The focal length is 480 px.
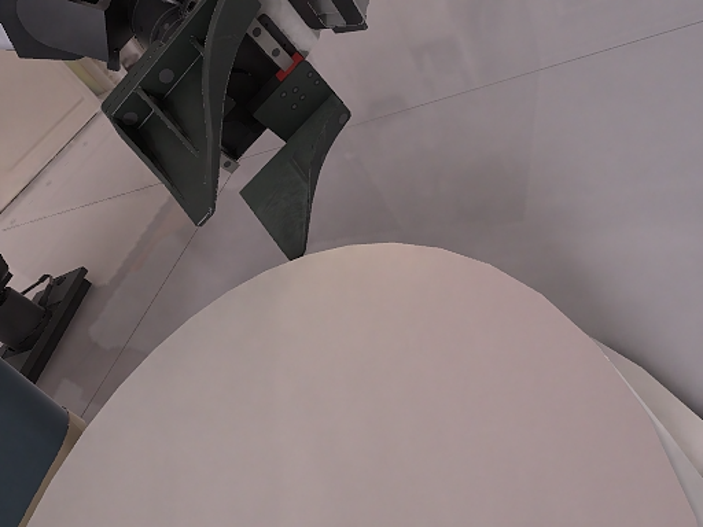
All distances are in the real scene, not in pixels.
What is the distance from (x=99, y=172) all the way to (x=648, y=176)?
1.10 meters

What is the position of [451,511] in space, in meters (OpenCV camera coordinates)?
(0.033, 0.081, 0.156)

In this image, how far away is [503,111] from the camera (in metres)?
0.50

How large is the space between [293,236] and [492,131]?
0.883 feet

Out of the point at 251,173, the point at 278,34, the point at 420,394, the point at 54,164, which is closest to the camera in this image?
the point at 420,394

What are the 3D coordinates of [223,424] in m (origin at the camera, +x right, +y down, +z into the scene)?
(-0.062, 0.078, 0.230)

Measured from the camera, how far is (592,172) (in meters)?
0.39

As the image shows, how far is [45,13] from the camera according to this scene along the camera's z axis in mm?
309

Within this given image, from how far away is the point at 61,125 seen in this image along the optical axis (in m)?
1.45

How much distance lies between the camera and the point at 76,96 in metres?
1.49

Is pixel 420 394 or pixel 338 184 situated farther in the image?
pixel 338 184

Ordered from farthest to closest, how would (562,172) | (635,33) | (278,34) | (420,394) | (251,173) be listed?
(251,173)
(635,33)
(562,172)
(278,34)
(420,394)

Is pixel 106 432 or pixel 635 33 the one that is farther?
pixel 635 33

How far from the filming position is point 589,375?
6.42 inches

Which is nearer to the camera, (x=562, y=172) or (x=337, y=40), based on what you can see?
(x=562, y=172)

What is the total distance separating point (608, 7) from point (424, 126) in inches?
9.28

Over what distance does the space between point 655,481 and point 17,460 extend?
1.287 feet

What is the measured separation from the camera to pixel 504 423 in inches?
6.55

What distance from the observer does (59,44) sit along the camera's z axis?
1.060 ft

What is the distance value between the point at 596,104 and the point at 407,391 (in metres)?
0.37

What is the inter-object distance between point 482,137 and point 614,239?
19.2 centimetres

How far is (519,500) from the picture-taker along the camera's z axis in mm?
149

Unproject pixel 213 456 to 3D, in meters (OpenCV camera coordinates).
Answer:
(-0.064, 0.089, 0.220)
